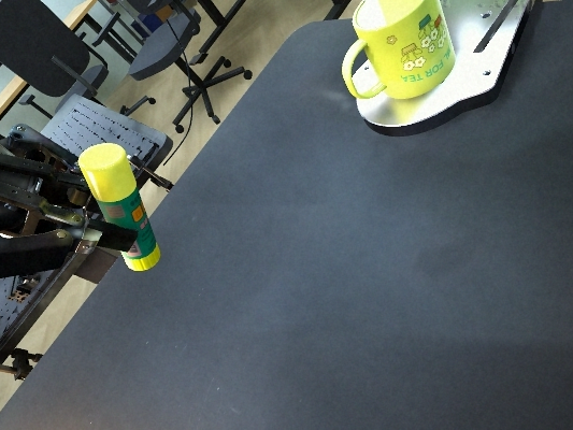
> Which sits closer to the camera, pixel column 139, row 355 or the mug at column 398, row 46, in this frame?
the mug at column 398, row 46
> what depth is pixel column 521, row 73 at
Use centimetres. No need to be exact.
39 cm
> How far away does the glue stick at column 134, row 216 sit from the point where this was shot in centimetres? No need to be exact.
27 cm
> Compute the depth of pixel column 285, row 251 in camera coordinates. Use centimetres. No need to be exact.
44 cm
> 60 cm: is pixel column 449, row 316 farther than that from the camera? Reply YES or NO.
NO
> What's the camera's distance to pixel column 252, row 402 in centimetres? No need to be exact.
36 cm
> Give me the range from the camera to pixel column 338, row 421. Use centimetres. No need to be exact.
31 cm
